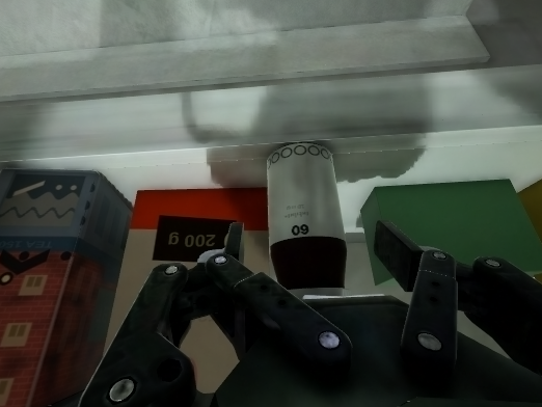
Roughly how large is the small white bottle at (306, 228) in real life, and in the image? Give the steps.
Physical size ≈ 9.1 cm
Opposite edges: (304, 142), (309, 287)
Size in the image = sqrt((309 - 304)^2 + (287 - 142)^2) = 145 px
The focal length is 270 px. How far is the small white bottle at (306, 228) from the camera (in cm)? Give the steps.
Depth = focal length * physical size / size in the image = 270 * 9.1 / 145 = 16.9 cm
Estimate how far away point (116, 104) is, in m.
0.216
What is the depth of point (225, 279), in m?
0.100
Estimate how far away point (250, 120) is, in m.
0.198
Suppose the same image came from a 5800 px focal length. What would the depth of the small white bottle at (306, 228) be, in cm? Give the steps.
Depth = focal length * physical size / size in the image = 5800 * 9.1 / 145 = 364.0 cm
